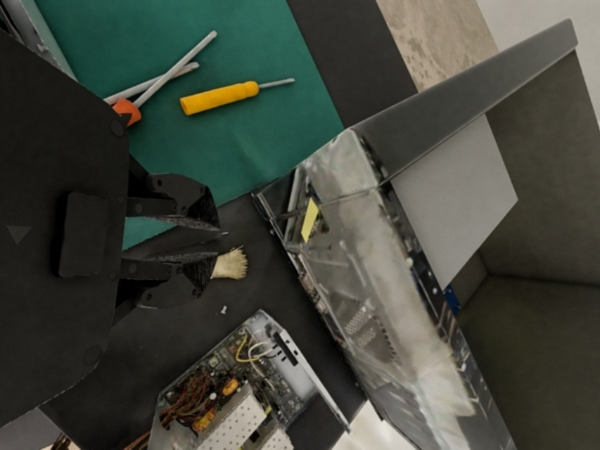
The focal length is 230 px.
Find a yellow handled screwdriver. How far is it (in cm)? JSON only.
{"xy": [240, 89], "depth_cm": 29.2}
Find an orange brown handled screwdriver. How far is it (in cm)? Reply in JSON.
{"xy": [151, 82], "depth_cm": 25.7}
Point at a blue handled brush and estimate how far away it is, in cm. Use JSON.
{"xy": [234, 269], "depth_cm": 28.3}
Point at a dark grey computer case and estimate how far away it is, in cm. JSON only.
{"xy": [501, 192], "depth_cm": 20.4}
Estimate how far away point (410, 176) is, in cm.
15.6
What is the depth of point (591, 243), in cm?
36.0
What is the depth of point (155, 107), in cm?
26.6
